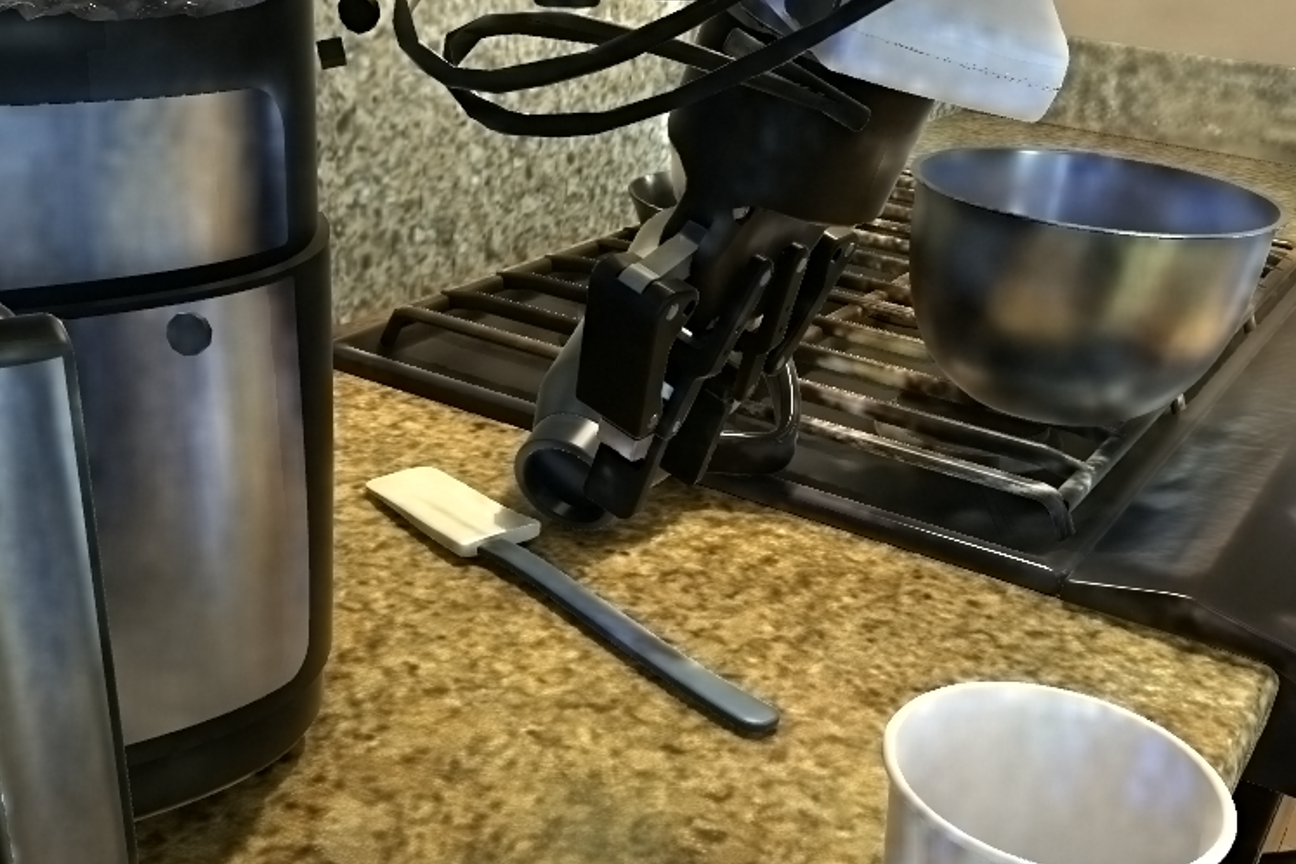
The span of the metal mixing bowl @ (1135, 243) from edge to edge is 6.8 inches.
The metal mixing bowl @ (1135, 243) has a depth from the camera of 28.4 inches.
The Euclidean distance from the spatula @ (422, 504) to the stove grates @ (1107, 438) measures 15.2 inches.
